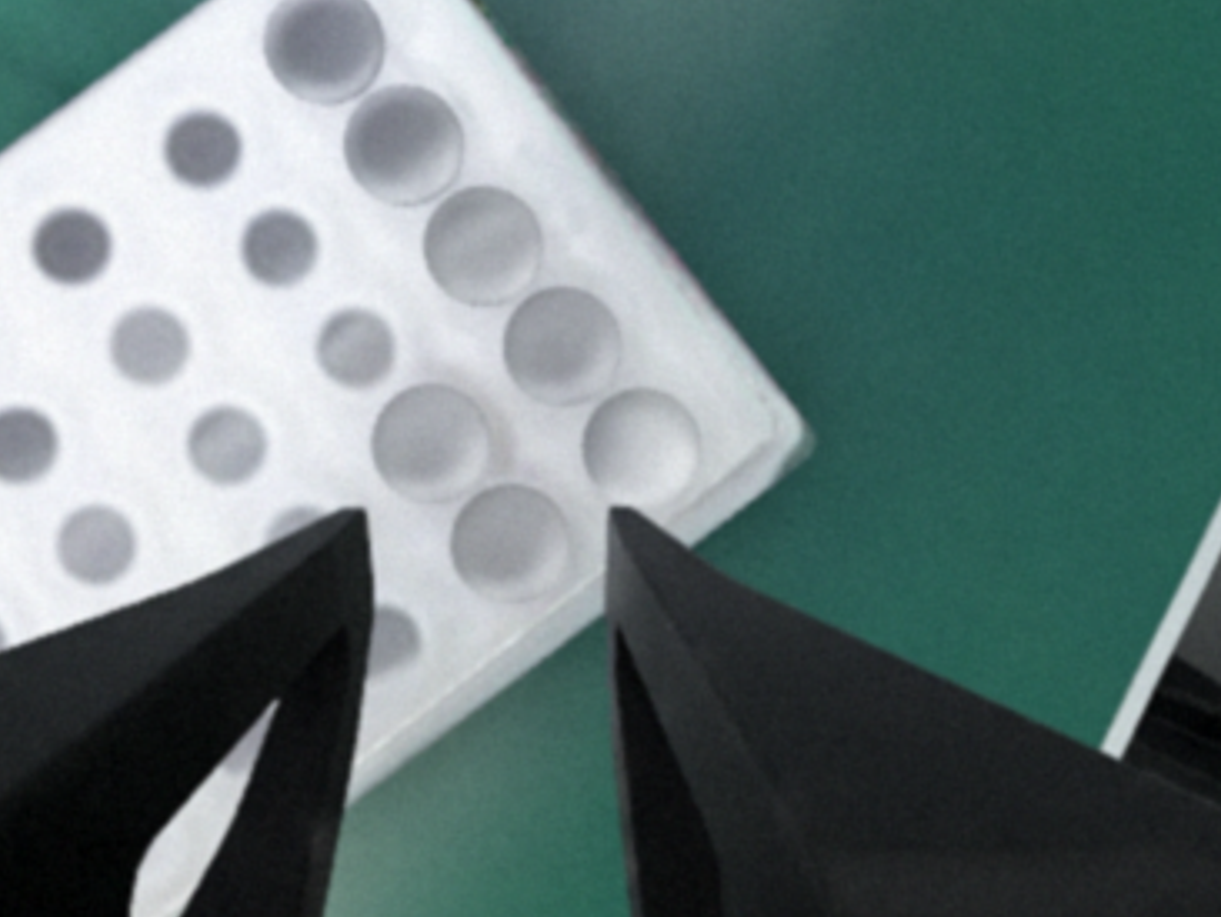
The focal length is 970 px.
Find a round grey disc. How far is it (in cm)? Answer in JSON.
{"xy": [508, 548], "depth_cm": 16.0}
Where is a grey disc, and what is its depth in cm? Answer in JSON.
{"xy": [495, 248], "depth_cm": 16.0}
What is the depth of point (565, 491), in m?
0.162
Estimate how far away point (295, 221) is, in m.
0.162
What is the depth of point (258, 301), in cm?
16.1
